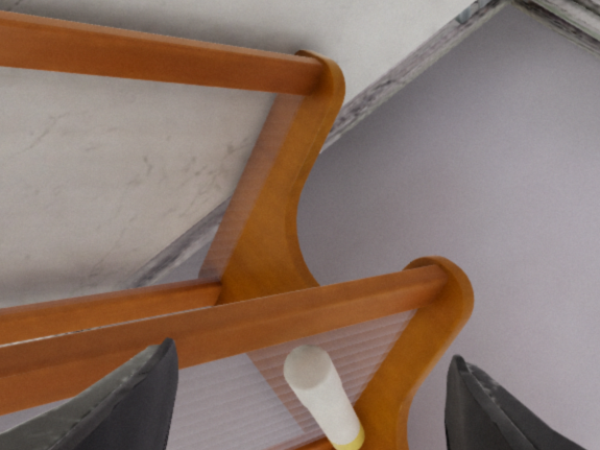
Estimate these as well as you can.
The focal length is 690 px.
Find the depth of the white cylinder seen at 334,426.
0.338 m.
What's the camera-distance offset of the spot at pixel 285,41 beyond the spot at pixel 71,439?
0.307 m.
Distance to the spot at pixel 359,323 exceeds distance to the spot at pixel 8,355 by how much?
0.118 m.
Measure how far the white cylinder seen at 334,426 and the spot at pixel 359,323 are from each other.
0.060 m.
